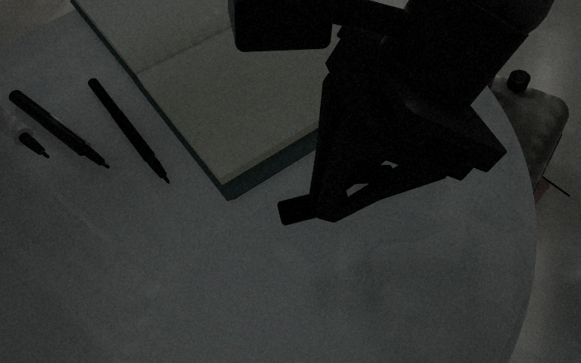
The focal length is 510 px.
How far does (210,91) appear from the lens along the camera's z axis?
41.9 cm

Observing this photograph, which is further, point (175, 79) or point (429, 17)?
point (175, 79)

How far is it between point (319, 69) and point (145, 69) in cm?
15.1

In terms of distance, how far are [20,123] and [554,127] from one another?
941mm

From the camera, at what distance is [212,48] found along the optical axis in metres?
0.450

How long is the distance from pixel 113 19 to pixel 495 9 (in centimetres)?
36.7

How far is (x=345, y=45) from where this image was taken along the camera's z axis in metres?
0.276

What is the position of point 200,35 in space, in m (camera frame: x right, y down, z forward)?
(-0.082, -0.133, 0.458)

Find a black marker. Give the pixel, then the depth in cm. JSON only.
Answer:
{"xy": [82, 147], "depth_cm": 38.9}

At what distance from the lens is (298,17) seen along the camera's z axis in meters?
0.209

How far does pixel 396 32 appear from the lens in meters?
0.237

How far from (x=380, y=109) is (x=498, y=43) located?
60mm

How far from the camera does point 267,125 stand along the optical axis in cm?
39.4

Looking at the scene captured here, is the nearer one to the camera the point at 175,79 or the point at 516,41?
the point at 516,41

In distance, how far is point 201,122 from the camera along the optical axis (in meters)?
0.400

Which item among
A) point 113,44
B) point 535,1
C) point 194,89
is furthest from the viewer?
point 113,44

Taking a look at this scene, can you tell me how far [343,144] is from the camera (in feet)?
0.835

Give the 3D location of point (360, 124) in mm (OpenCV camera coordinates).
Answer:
(34, -27, 242)
